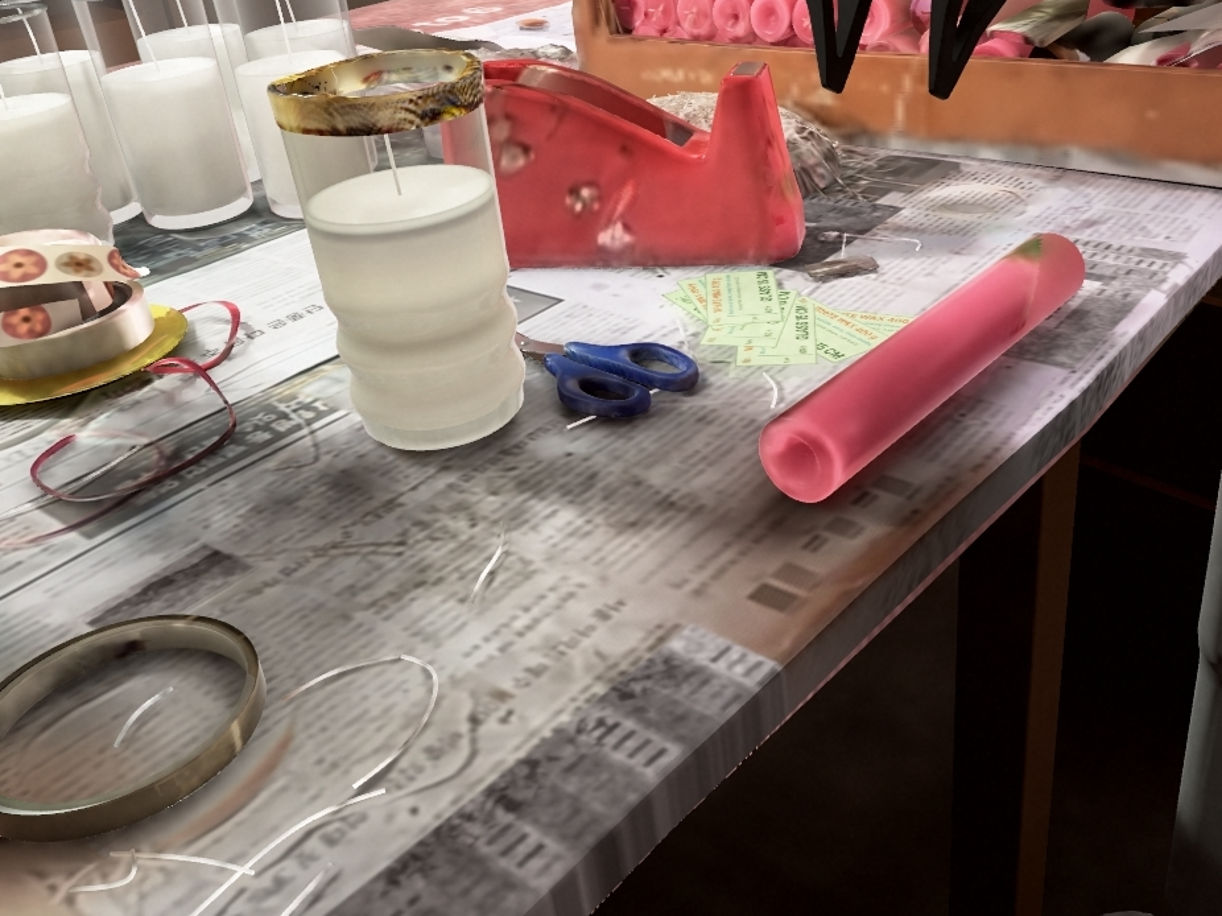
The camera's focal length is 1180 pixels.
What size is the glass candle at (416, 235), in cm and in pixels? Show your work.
Real span ≈ 16.8 cm
Opposite edges: (368, 54), (472, 440)
Span in pixels = √((472 - 368)² + (440 - 54)²) = 400 px
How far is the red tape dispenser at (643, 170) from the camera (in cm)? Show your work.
Real span ≈ 9.8 cm
Opposite edges: (643, 98), (643, 266)
Span in pixels = 266 - 98 = 168 px
Distance from the camera = focal length · real span / span in pixels = 1180 · 9.8 / 168 = 68.8 cm
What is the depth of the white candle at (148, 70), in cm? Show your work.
Real span ≈ 7.6 cm
Opposite edges: (101, 87), (215, 47)
Span in pixels = √((215 - 101)² + (87 - 47)²) = 121 px
Distance from the camera = focal length · real span / span in pixels = 1180 · 7.6 / 121 = 74.1 cm
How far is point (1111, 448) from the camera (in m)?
1.241
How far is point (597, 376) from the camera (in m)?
0.531
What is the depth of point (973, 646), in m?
0.866
